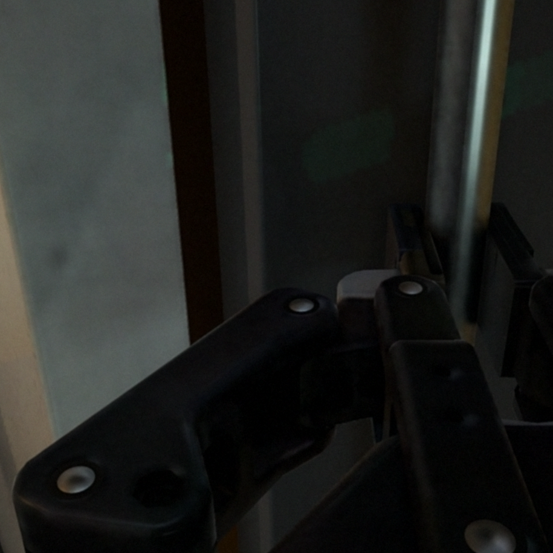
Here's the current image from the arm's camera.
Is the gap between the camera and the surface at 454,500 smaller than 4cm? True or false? false
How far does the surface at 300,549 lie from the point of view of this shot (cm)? 7.9
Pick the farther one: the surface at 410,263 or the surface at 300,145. surface at 300,145
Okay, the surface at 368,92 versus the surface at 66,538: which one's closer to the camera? surface at 66,538
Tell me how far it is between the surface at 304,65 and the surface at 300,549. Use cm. 10.3
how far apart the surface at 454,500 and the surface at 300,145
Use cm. 9.9
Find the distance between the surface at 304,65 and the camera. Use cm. 15.2
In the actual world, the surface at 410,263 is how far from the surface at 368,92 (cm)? 4.6
